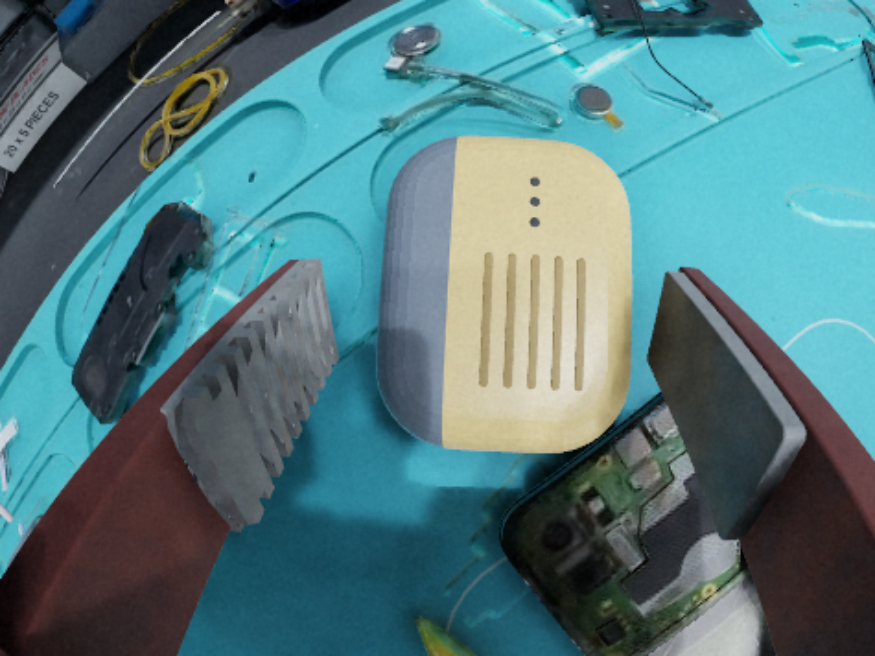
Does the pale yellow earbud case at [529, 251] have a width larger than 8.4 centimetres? nope
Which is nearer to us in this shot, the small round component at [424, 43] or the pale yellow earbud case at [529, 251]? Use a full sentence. Of the two, the small round component at [424, 43] and the pale yellow earbud case at [529, 251], the one nearest the camera is the pale yellow earbud case.
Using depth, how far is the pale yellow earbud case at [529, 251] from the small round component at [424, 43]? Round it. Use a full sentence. The Euclidean distance from the pale yellow earbud case at [529, 251] to the small round component at [424, 43] measures 8 centimetres.
